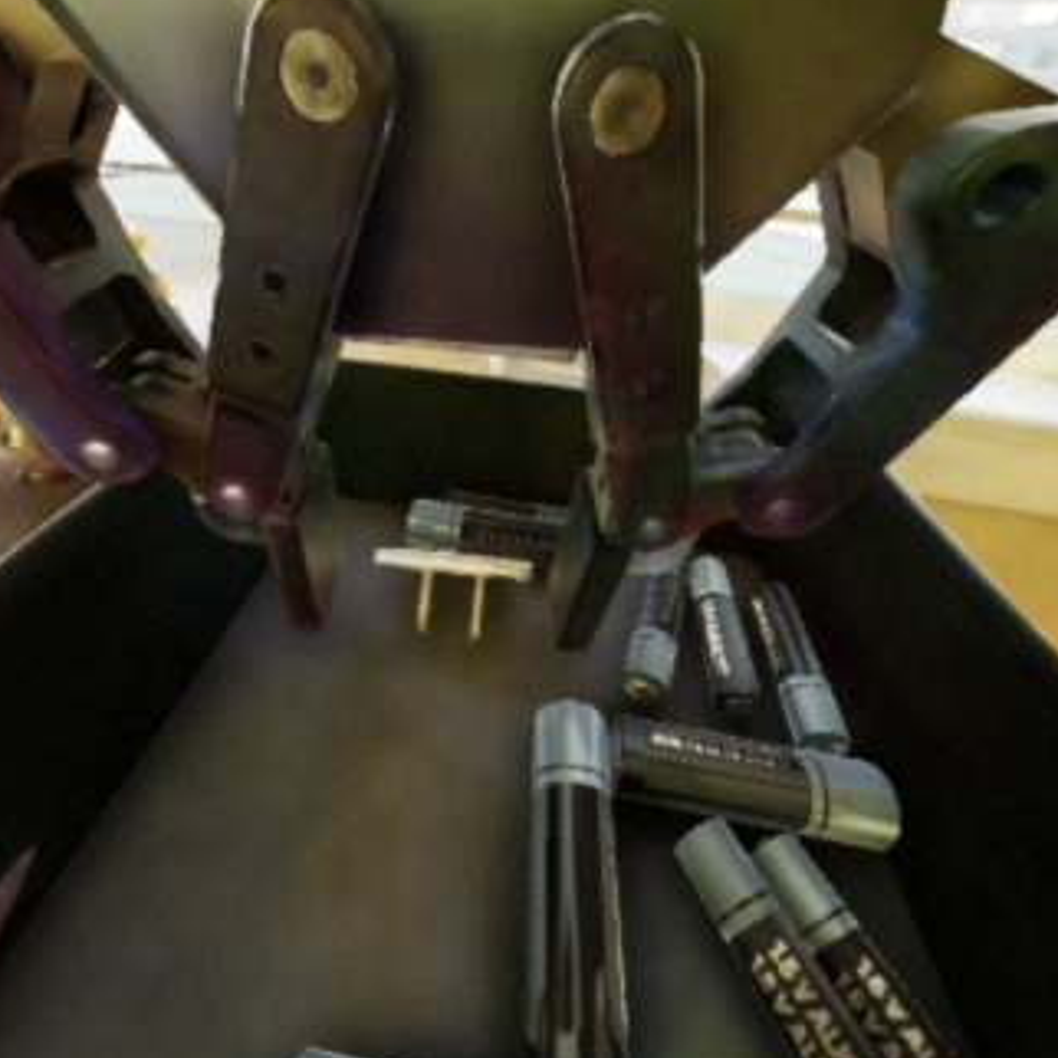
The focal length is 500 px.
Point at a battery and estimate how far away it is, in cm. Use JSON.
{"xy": [731, 655], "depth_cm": 11.7}
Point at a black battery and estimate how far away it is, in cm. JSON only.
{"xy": [573, 911], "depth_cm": 7.3}
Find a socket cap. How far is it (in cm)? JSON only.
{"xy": [471, 563], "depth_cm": 11.1}
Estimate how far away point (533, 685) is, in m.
0.118
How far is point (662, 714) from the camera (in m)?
0.115
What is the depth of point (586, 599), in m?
0.098
